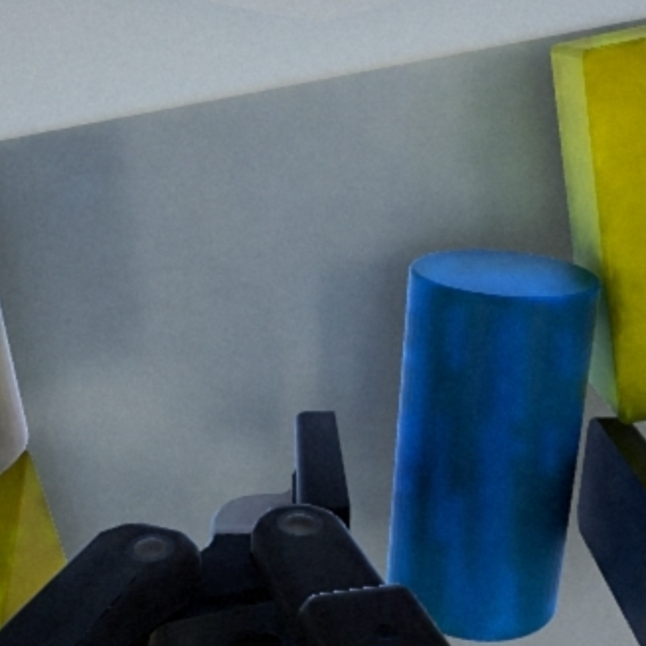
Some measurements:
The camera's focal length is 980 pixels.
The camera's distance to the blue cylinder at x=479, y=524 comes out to 0.156 meters.
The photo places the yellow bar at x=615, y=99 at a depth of 0.146 meters.
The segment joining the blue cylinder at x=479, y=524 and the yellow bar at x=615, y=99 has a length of 0.068 meters.
